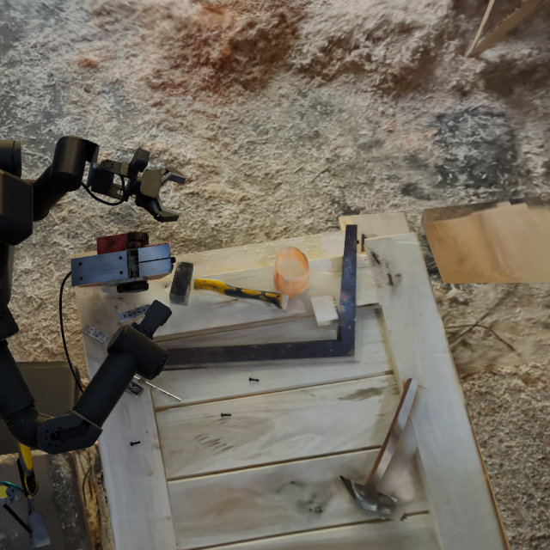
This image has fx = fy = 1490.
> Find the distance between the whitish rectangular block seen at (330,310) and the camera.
About 3.70 m
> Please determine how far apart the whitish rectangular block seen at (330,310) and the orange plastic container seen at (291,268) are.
About 0.16 m
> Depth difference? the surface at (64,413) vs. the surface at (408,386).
About 0.70 m
